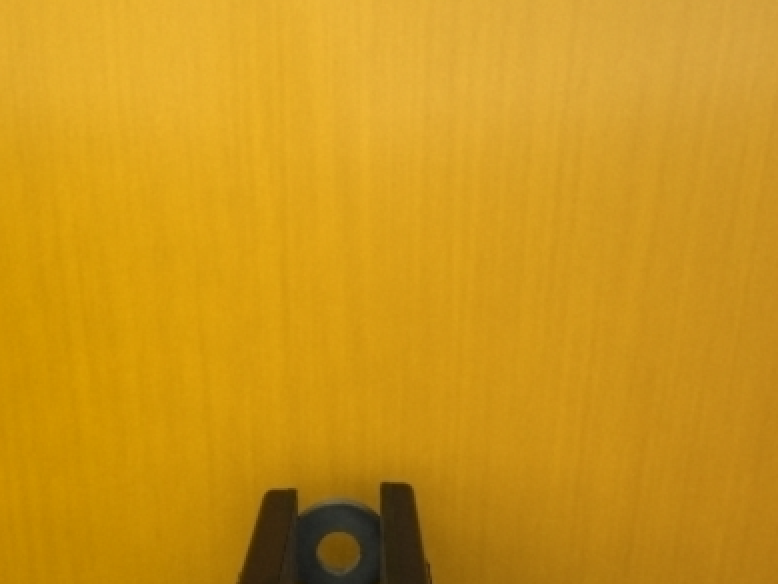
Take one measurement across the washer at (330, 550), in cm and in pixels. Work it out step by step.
True span ≈ 1.6 cm
Opposite edges: (298, 550), (379, 550)
Span in the image = 379 − 298 = 81 px
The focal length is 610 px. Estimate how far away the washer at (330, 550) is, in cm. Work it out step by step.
Distance from the camera = focal length × true span / span in the image = 610 × 1.6 / 81 = 12.0 cm
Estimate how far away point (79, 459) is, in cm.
14.1
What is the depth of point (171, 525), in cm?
14.2
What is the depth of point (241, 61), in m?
0.13
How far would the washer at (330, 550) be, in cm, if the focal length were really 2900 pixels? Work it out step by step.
Distance from the camera = focal length × true span / span in the image = 2900 × 1.6 / 81 = 57.3 cm
